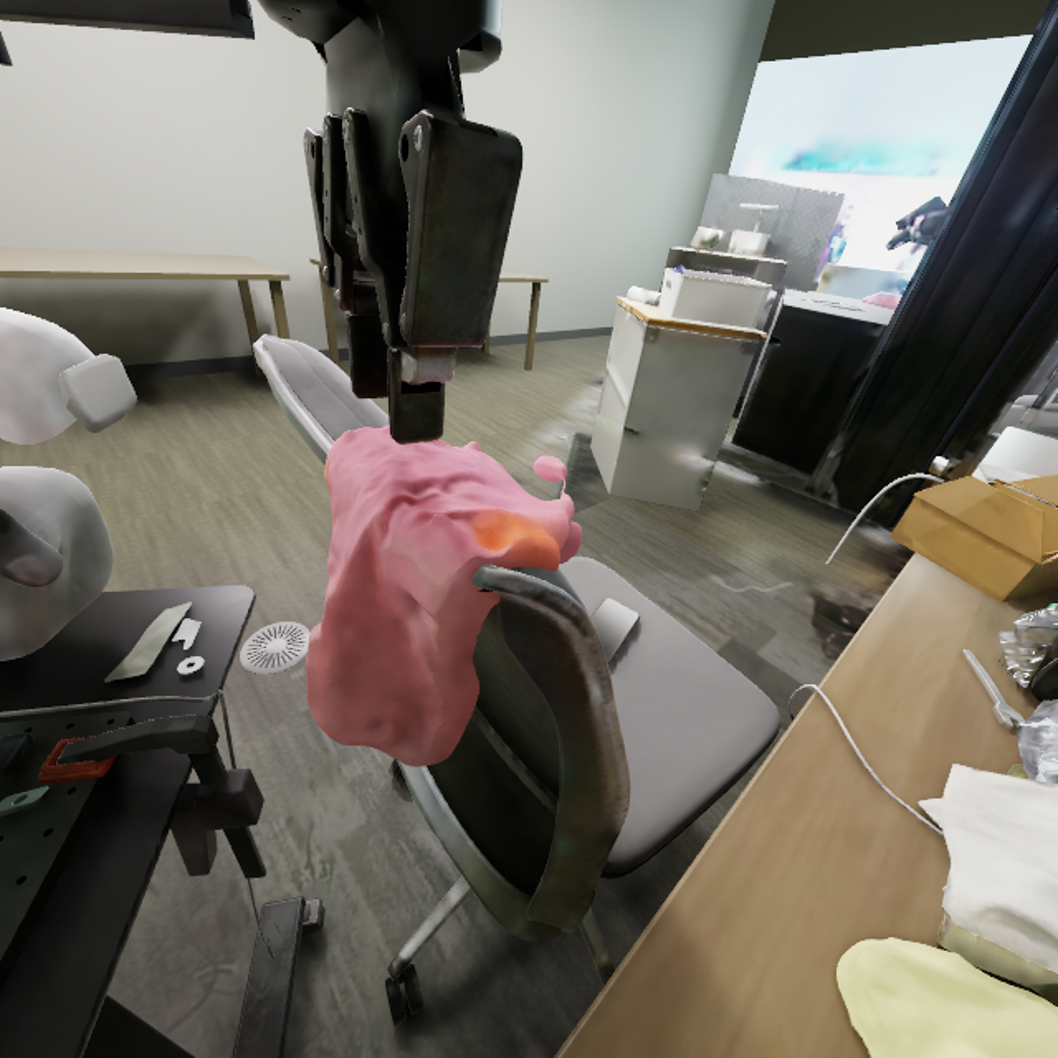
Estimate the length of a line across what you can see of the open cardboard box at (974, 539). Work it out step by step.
True size ≈ 19.5 cm
Edge pixels: (973, 476), (975, 586)
Size in pixels = √((975 - 973)² + (586 - 476)²) = 110 px
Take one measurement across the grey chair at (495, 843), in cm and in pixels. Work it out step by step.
True size ≈ 81.1 cm
Edge pixels: (388, 1000), (659, 606)
Size in pixels = √((659 - 388)² + (1000 - 606)²) = 478 px
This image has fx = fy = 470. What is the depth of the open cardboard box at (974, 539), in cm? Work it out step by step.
Distance = focal length · true size / size in pixels = 470 · 19.5 / 110 = 83.3 cm
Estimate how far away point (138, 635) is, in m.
0.436
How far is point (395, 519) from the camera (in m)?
0.213
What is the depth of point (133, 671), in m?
0.397
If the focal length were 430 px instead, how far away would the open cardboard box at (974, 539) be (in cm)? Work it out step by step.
Distance = focal length · true size / size in pixels = 430 · 19.5 / 110 = 76.2 cm
